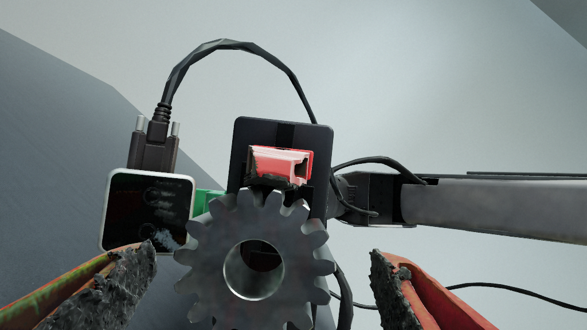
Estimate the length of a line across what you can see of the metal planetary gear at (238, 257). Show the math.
True size ≈ 4.2 cm
Edges: (173, 257), (333, 257)
Apparent size = 333 − 173 = 160 px
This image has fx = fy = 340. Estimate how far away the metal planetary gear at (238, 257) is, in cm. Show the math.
Depth = focal length × true size / apparent size = 340 × 4.2 / 160 = 8.9 cm
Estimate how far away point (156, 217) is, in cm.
17.0
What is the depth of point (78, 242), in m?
0.30
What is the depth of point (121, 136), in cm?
67.7
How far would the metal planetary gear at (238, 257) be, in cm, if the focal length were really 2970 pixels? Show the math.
Depth = focal length × true size / apparent size = 2970 × 4.2 / 160 = 78.0 cm
